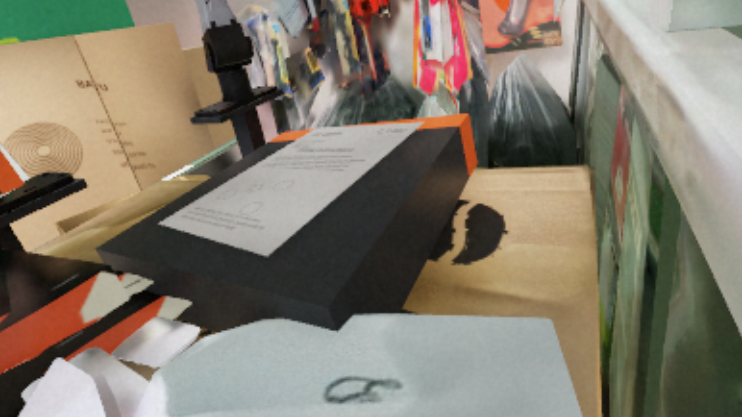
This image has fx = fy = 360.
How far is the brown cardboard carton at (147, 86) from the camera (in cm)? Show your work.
Actual span ~ 49.3 cm
Endpoints: (122, 28), (183, 166)
Apparent span = sqrt((183 - 122)**2 + (166 - 28)**2) = 151 px
Depth = focal length * actual span / apparent span = 360 * 49.3 / 151 = 117.5 cm
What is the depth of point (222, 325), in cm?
17.3
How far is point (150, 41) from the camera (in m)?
1.22
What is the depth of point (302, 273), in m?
0.14
